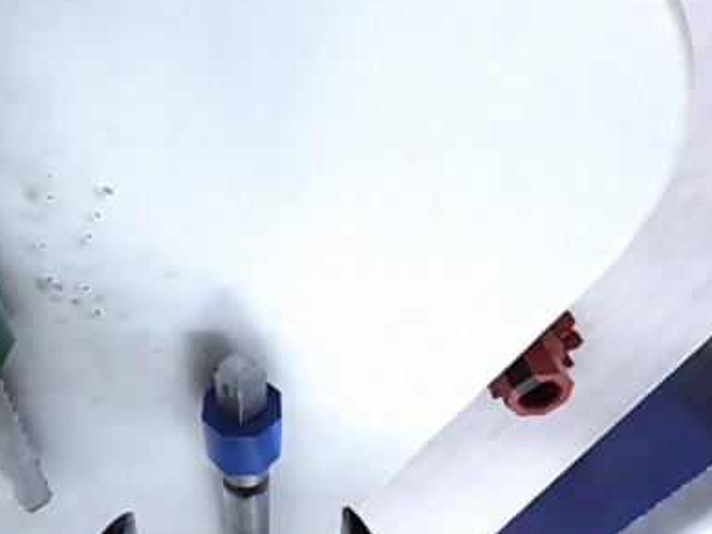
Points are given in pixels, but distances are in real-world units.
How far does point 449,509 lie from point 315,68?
0.278 meters

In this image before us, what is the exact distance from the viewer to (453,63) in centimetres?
10.0

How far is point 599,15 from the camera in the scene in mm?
100

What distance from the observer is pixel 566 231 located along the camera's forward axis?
0.125 meters

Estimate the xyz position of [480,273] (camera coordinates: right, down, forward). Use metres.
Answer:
(0.029, 0.002, 0.128)

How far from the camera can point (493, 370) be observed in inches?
5.85

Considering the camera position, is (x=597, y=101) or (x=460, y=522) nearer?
(x=597, y=101)

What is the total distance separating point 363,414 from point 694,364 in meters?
0.440

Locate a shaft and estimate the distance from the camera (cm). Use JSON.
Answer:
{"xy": [253, 417], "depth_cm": 12.5}

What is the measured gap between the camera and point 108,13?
3.45 inches

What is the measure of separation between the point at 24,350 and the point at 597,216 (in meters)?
0.140

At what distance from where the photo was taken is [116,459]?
0.152m

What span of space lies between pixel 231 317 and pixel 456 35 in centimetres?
7.6

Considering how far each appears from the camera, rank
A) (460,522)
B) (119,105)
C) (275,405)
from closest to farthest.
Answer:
1. (119,105)
2. (275,405)
3. (460,522)

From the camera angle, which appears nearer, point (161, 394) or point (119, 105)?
point (119, 105)

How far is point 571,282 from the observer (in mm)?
134

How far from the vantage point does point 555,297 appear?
13.6cm

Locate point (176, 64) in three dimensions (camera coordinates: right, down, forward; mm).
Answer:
(-32, -35, 93)
